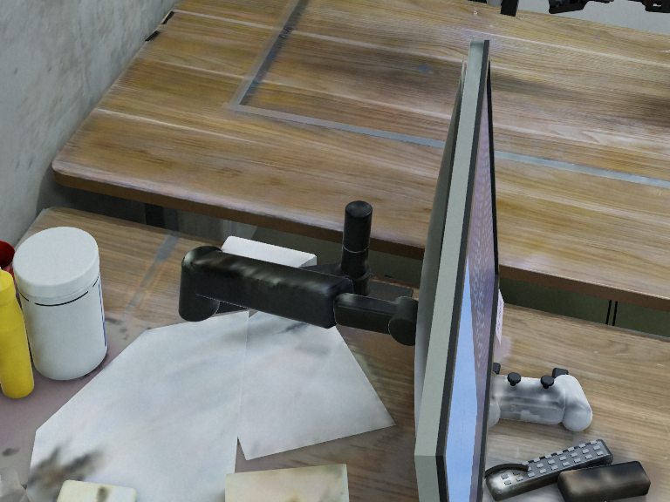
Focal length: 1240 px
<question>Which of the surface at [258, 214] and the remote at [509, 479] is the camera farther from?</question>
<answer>the surface at [258, 214]</answer>
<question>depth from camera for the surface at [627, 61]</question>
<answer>7.3ft</answer>
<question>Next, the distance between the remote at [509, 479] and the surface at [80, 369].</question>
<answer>1.9ft</answer>
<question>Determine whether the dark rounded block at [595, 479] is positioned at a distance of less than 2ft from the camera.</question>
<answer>no</answer>
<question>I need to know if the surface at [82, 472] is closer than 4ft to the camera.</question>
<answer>no</answer>
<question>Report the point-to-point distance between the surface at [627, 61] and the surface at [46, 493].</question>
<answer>4.2ft</answer>
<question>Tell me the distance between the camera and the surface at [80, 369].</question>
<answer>5.5ft</answer>
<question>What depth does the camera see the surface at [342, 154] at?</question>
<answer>6.5ft</answer>
